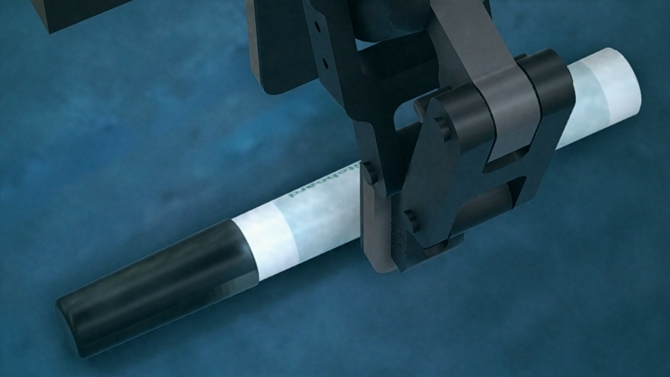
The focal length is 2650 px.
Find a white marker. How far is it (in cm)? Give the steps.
Pixel: (322, 226)
Edge pixels: (295, 189), (324, 252)
Span in the image = √((324 - 295)² + (252 - 189)²) = 69 px
Real span ≈ 1.5 cm
Distance = focal length × real span / span in the image = 2650 × 1.5 / 69 = 57.6 cm
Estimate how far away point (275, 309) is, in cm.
59.6
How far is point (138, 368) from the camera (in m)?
0.588
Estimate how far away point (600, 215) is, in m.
0.610
